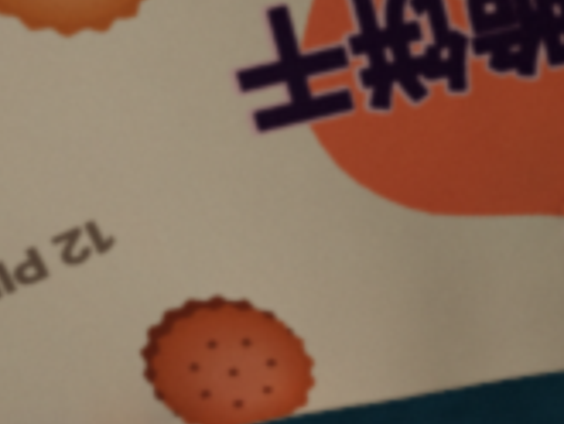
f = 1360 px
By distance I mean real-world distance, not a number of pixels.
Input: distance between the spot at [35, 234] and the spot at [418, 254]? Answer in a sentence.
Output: The real-world distance between the spot at [35, 234] and the spot at [418, 254] is approximately 5.1 cm.
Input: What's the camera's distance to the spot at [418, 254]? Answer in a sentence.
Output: The camera's distance to the spot at [418, 254] comes out to 18.1 cm.
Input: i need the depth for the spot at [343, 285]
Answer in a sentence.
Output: Along the camera's viewing axis, the spot at [343, 285] is 18.3 cm out.
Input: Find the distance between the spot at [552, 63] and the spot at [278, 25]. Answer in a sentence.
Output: The straight-line distance between the spot at [552, 63] and the spot at [278, 25] is 3.6 cm.
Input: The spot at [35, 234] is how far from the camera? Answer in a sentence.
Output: The spot at [35, 234] appears at a camera distance of 18.6 cm.
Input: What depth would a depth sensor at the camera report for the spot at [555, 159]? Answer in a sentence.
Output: In this image, the depth of the spot at [555, 159] is roughly 17.6 cm.
